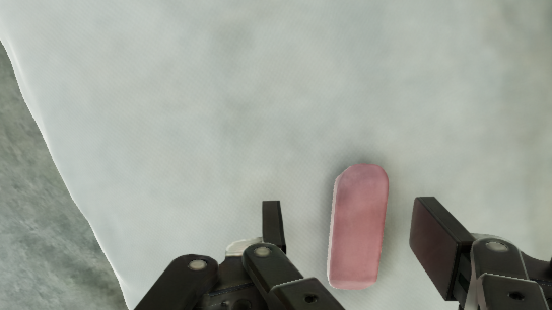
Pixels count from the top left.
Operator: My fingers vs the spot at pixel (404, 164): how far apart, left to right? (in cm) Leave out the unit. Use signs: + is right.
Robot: +2.8
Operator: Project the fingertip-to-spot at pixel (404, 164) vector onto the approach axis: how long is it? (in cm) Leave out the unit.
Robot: 2.1
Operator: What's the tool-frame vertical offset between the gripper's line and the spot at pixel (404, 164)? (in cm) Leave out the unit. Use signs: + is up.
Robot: +1.5
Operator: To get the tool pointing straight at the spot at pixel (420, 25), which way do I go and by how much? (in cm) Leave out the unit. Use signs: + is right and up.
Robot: [+2.6, +6.8]
